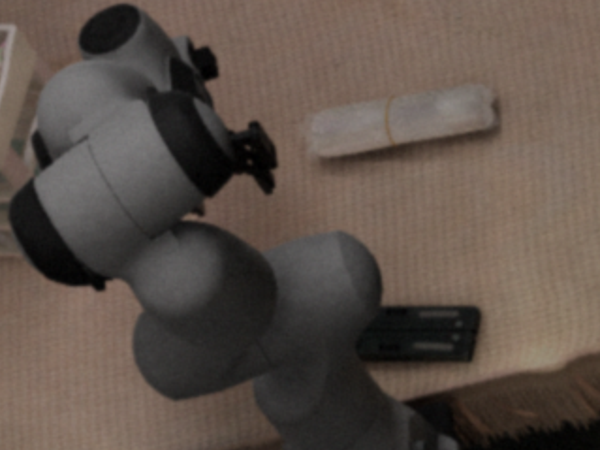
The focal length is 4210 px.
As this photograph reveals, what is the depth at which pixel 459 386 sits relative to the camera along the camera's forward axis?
14.529 ft

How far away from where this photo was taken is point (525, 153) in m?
4.548

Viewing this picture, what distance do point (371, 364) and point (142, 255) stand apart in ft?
2.251

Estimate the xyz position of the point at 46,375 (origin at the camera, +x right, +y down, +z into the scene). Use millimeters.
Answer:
(-280, 166, 4634)

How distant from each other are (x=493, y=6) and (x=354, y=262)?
678 millimetres

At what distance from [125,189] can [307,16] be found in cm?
100.0

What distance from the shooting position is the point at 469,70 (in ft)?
15.205

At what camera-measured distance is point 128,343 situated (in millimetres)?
4613

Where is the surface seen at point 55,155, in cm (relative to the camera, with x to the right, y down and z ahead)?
(-22.8, -6.5, 391.8)

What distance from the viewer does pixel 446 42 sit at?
4.666m

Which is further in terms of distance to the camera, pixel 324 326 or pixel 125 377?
pixel 125 377

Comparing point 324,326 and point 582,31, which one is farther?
point 582,31

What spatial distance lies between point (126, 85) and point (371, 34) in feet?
2.795

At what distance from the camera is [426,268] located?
4518mm

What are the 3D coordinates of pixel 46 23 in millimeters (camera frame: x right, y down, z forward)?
(-296, -234, 4899)

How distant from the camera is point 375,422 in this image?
4.252 metres

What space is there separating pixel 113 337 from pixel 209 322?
0.757 meters

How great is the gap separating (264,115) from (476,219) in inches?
12.38

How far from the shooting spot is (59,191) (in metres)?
3.810

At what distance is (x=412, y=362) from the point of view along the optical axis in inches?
175.66
